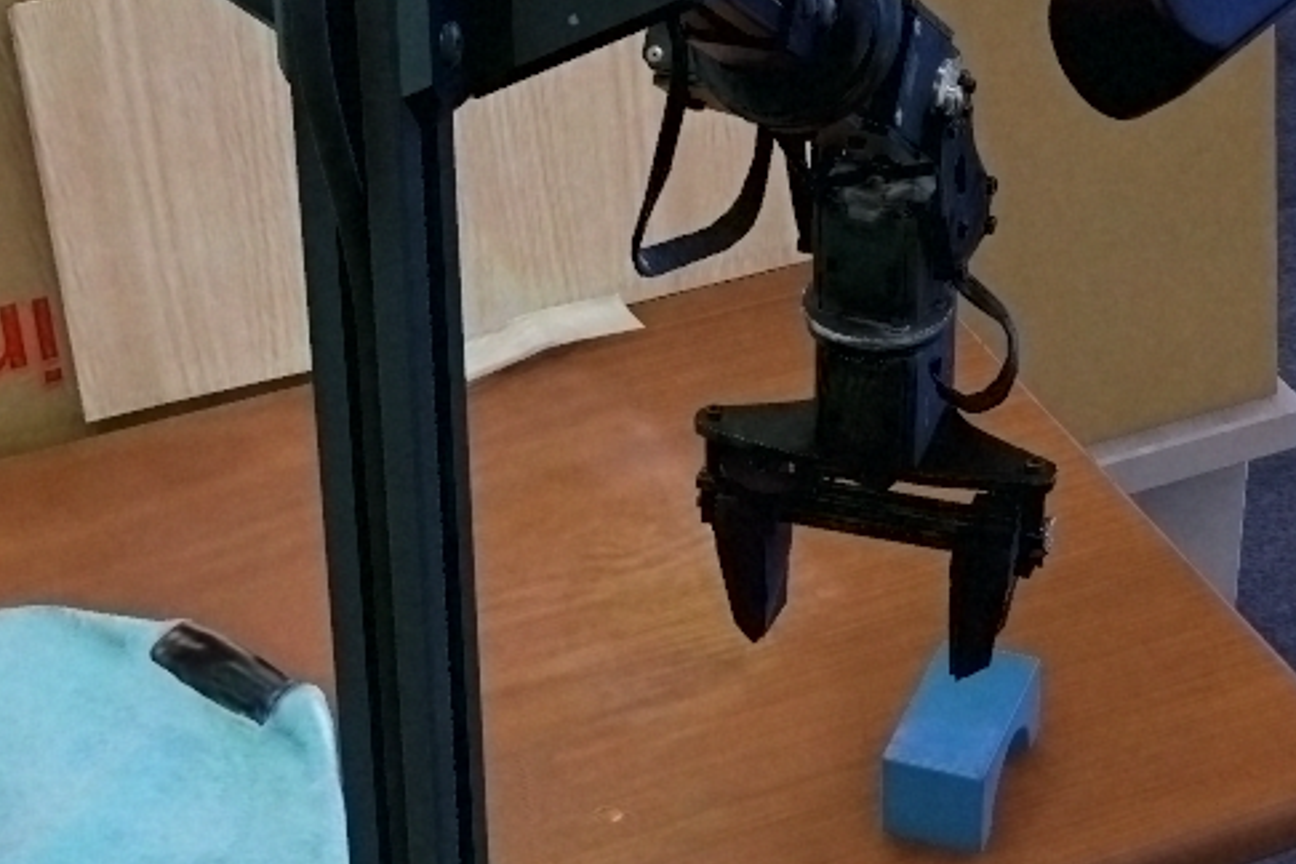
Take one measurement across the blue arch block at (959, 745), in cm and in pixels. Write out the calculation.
Physical size: about 3.2 cm
Edges: (901, 718), (1002, 765)
Apparent size = sqrt((1002 - 901)^2 + (765 - 718)^2) = 111 px
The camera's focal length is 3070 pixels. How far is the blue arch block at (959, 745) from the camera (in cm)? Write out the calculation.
Distance = focal length * physical size / apparent size = 3070 * 3.2 / 111 = 88.5 cm
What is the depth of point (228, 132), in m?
1.03
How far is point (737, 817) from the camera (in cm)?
89.4
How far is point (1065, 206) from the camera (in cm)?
119.6
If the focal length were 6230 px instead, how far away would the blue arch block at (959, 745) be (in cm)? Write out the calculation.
Distance = focal length * physical size / apparent size = 6230 * 3.2 / 111 = 179.6 cm
